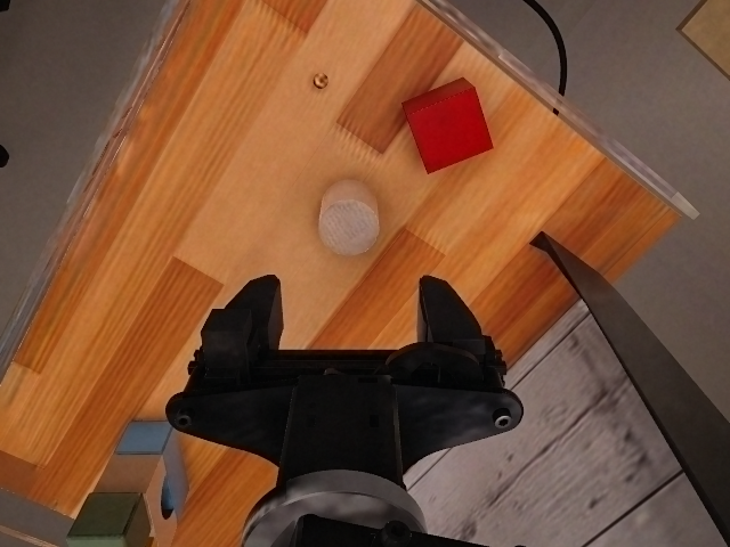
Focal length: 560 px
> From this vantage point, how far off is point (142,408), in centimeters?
35.0
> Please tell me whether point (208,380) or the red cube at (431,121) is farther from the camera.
red cube at (431,121)
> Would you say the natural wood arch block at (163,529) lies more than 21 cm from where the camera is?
yes
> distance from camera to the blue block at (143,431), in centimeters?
34.5
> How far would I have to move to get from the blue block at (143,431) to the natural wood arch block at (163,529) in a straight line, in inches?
2.3
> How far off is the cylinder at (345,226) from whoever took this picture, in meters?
0.263
